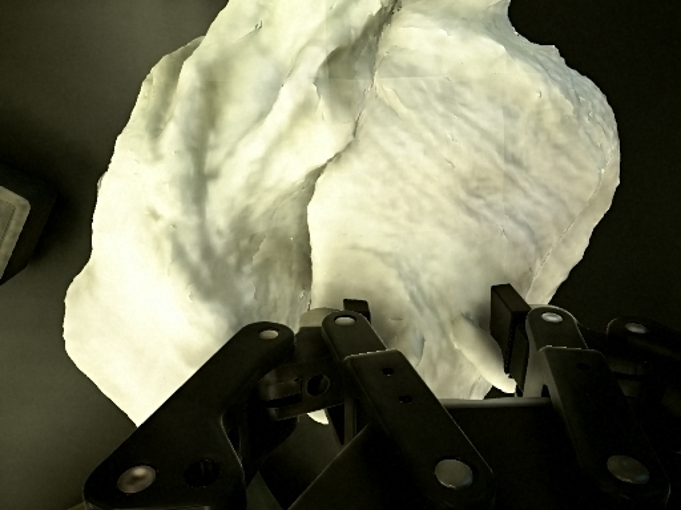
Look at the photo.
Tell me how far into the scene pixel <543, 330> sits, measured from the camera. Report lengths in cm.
~12.3 cm.
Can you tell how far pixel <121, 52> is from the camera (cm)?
~23.5 cm.
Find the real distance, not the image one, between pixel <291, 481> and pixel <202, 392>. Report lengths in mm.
~250 mm.
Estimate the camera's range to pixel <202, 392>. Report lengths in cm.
~9.9 cm.
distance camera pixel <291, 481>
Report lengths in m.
~0.321 m.
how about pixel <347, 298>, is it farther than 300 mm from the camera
No.
